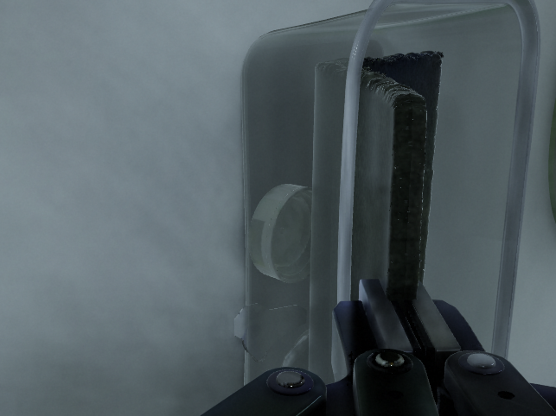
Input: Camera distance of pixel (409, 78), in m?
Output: Its depth is about 0.240 meters.
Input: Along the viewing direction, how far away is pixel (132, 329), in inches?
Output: 7.7 inches, roughly.
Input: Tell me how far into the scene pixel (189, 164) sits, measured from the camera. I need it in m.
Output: That's 0.200 meters.
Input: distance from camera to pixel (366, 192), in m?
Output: 0.172 meters.
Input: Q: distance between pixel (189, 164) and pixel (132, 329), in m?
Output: Looks like 0.050 meters.
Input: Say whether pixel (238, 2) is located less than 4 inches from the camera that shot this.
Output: no
